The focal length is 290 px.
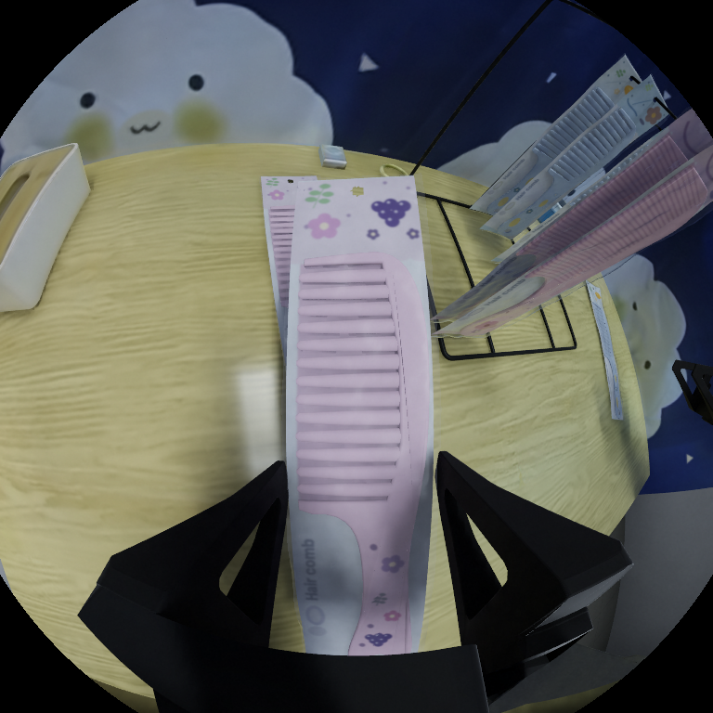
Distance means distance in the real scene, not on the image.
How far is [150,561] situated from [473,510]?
79 mm

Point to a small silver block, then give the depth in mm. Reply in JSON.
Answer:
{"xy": [338, 157], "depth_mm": 273}

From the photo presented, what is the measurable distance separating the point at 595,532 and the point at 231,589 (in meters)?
0.105

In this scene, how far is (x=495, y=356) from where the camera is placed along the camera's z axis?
10.30 inches

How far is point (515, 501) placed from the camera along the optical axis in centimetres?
5.7

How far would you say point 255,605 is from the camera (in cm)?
6.5

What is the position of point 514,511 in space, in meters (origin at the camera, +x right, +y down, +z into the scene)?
(0.037, 0.036, 0.053)

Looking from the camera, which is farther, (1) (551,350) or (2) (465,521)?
(1) (551,350)

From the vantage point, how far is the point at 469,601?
6.2cm

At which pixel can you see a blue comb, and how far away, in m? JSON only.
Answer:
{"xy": [590, 163], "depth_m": 0.164}

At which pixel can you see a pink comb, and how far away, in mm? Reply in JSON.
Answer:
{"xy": [369, 563], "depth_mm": 98}

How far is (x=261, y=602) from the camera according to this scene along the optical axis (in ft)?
0.216

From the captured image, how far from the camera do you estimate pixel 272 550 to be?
0.263 ft

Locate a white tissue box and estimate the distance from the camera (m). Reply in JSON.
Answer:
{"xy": [79, 194], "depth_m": 0.158}

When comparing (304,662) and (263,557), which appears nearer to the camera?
(304,662)

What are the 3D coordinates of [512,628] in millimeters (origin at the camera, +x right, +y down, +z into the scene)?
(34, 59, 36)

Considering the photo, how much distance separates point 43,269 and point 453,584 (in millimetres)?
348

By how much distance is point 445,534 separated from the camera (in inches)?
3.43

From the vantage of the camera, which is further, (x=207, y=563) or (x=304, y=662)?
(x=207, y=563)

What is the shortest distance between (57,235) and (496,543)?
356mm

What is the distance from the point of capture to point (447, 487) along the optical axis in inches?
3.45
